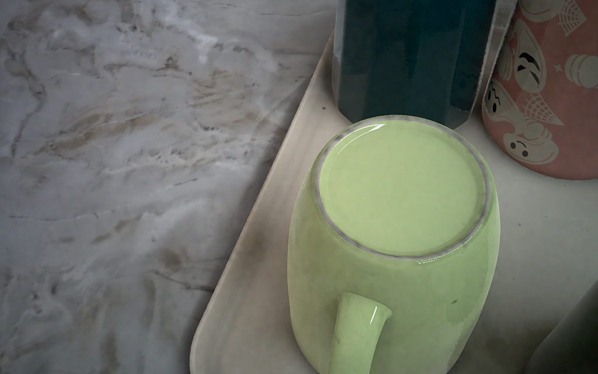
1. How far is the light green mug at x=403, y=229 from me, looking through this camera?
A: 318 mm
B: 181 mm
B
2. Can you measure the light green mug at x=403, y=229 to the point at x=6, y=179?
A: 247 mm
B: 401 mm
A
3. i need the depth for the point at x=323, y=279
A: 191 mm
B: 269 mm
A
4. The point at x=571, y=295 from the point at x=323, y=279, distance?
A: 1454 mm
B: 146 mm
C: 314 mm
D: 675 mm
B
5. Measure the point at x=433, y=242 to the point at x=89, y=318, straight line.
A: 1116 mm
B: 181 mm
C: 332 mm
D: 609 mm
B
